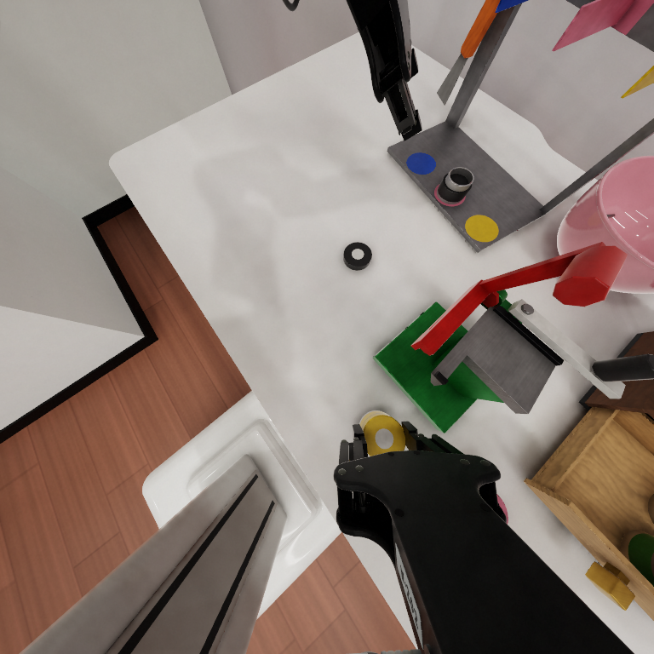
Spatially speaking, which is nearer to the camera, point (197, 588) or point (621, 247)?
point (621, 247)

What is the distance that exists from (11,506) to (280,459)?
1320mm

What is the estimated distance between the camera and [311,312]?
0.798 feet

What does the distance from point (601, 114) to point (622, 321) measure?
294 millimetres

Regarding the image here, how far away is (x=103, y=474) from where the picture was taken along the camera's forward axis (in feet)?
2.791

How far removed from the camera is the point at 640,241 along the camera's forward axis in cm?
23.9

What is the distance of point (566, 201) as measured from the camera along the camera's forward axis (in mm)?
279

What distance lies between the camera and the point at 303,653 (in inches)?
27.45

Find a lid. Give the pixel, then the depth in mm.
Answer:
(352,255), 251 mm

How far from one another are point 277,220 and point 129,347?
3.684 feet

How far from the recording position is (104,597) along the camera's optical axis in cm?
19.8

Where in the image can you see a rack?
(510, 209)

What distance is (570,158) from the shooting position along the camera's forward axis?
0.311 metres

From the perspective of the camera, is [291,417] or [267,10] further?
[267,10]

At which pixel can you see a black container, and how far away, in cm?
[451,182], 25.0 cm

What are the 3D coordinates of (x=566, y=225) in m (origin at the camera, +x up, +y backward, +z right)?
(0.117, -0.221, 0.277)

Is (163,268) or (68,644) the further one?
(163,268)

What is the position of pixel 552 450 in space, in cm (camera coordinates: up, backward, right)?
(-13.0, -20.0, 23.6)

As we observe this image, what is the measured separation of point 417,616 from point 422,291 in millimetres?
251

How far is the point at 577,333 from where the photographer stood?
9.08 inches
